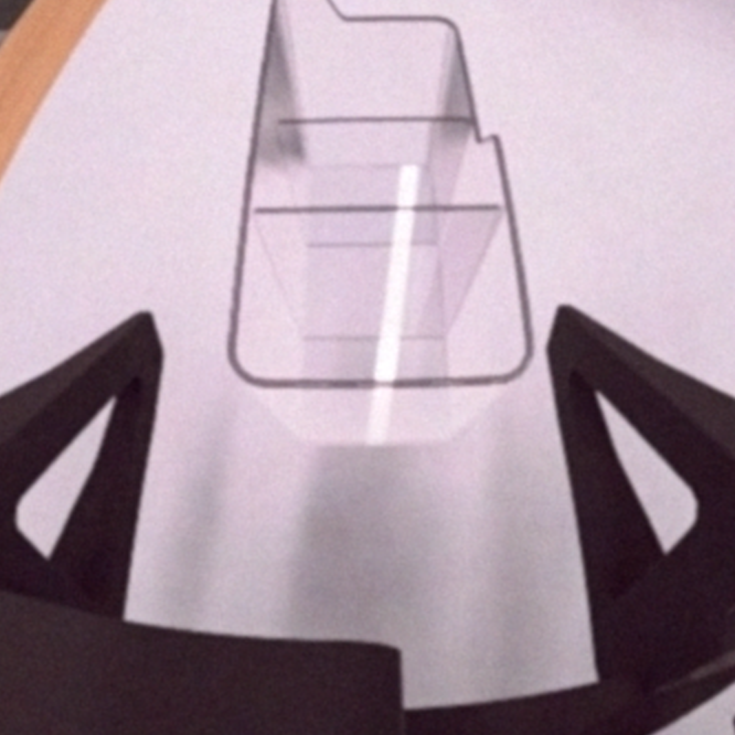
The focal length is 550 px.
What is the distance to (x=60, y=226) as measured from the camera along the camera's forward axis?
225 millimetres

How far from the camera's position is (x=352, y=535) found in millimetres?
192

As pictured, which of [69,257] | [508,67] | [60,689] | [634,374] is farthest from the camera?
[508,67]

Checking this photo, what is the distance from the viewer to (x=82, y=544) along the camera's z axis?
96 mm

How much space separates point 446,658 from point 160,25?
352mm

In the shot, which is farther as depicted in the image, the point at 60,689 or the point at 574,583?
the point at 574,583

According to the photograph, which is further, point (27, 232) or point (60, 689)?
point (27, 232)

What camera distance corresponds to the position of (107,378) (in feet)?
0.303

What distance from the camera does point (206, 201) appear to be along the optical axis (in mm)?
229

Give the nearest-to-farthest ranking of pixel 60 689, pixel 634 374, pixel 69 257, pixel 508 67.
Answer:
pixel 60 689
pixel 634 374
pixel 69 257
pixel 508 67

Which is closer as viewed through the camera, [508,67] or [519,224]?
[519,224]

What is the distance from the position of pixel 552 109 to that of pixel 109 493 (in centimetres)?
25.6

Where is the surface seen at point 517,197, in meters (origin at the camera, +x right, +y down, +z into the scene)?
(0.068, -0.073, 0.229)

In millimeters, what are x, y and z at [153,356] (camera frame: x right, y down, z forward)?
(-47, -1, 115)

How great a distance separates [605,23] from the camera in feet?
0.869

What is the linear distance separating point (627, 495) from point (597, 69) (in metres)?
0.251

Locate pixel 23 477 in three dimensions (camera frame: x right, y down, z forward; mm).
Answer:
(-48, 18, 67)

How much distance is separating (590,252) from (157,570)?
215 mm

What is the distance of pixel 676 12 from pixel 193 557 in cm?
41.2

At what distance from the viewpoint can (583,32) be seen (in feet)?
0.859

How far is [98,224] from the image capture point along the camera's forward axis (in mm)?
225

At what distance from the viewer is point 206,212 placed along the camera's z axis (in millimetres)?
227

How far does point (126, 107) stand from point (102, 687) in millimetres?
282
